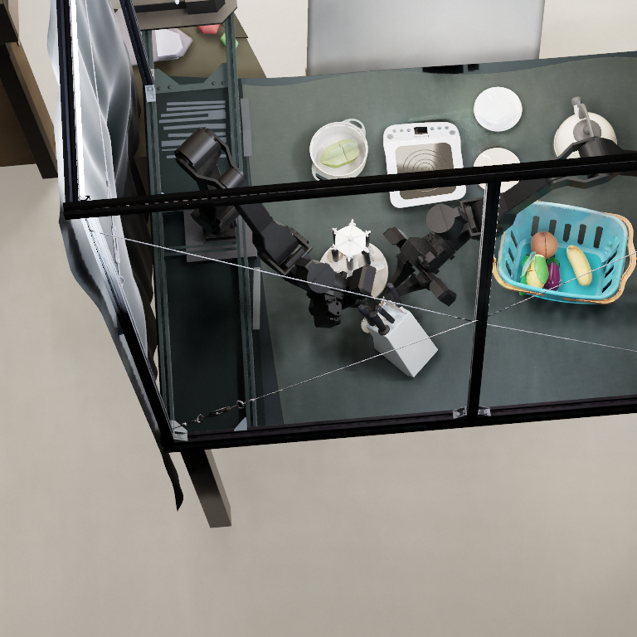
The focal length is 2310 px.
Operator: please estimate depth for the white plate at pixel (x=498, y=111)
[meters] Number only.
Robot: 4.70
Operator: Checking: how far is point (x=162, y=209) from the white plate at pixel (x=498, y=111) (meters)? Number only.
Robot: 1.54
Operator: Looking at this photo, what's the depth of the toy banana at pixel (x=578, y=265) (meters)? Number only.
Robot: 4.56
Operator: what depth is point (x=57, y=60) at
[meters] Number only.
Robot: 3.48
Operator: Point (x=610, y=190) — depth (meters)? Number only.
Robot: 4.64
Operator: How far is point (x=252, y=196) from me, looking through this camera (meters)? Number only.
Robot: 3.29
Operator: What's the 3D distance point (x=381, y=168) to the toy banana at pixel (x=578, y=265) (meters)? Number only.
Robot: 0.45
